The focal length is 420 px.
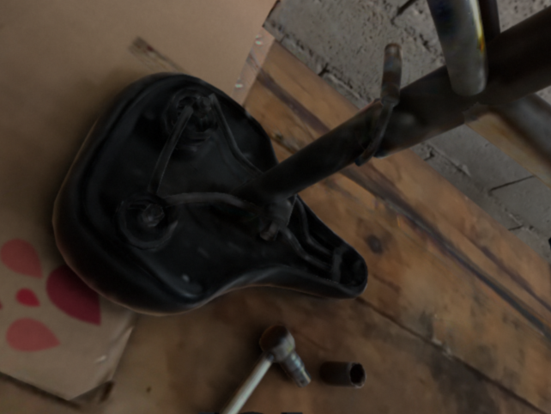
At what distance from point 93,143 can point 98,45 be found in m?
0.11

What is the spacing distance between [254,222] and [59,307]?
6.46 inches

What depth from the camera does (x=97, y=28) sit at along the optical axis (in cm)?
35.2

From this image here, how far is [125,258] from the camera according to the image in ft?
0.81

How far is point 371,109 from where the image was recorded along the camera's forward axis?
0.715 feet

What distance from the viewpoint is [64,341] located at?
272 mm

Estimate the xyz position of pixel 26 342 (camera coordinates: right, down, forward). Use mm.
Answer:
(-159, 86, 260)

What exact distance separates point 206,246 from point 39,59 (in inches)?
7.82

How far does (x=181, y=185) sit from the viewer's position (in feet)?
1.10

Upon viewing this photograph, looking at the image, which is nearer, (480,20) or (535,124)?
(480,20)

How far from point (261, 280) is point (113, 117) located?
167 mm

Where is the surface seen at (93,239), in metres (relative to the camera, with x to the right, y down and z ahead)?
(-0.112, 0.019, 0.249)

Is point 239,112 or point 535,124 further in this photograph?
point 239,112

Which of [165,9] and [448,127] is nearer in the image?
[448,127]

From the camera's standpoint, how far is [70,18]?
0.34m

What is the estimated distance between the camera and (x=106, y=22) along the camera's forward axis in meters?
0.36

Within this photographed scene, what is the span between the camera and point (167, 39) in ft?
1.28
